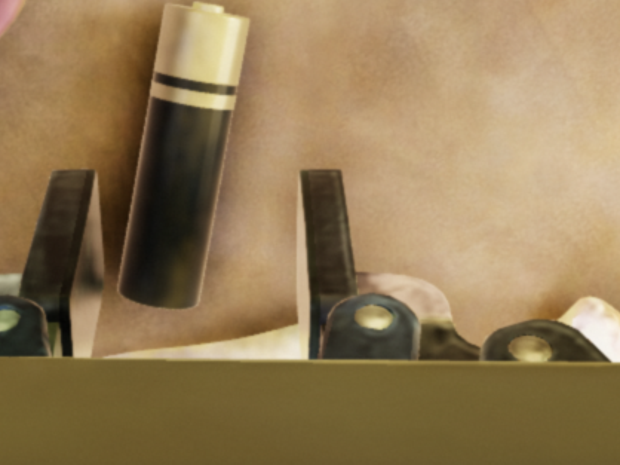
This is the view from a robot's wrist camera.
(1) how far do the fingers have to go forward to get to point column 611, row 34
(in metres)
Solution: ~0.03 metres
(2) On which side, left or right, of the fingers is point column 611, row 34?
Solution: Right
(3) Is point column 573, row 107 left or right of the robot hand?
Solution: Right
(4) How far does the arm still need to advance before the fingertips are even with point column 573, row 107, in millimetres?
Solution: ~23 millimetres
